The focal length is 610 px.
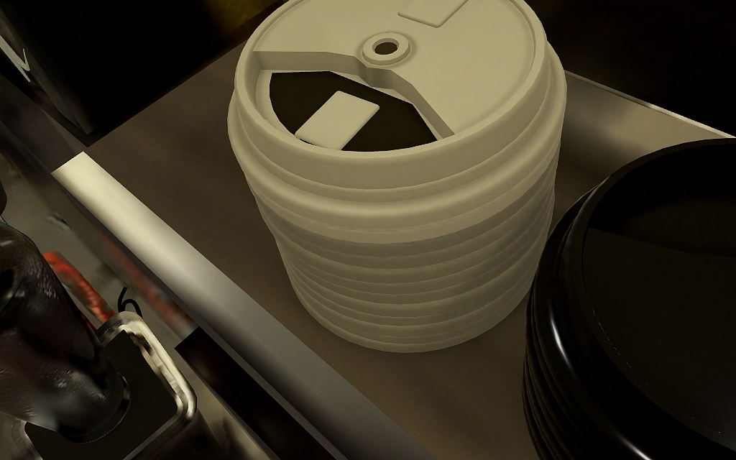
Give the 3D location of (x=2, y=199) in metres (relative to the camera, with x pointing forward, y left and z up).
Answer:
(1.439, 0.864, 0.072)

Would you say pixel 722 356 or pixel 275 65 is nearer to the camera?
pixel 722 356

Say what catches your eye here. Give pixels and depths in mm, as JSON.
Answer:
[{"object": "white lid", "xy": [474, 103], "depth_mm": 142}, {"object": "black lid", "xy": [560, 421], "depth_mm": 137}]

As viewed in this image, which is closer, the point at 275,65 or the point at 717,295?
the point at 717,295

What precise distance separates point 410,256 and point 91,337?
74.6cm

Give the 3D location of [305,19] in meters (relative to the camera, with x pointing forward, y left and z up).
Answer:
(0.174, 0.018, 0.060)

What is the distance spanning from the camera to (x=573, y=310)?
12.8cm

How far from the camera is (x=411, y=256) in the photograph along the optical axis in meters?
0.15

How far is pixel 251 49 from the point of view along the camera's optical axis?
16.8cm

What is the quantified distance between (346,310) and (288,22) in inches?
3.37

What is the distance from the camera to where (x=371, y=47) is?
0.16 m

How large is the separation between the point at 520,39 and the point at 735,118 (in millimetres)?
133

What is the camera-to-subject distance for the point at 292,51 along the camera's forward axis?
0.17 meters

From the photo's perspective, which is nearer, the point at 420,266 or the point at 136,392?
the point at 420,266

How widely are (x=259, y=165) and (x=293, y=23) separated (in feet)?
0.15

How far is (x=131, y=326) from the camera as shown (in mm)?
967

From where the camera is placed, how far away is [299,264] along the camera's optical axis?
0.18 meters

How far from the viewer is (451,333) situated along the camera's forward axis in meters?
0.19
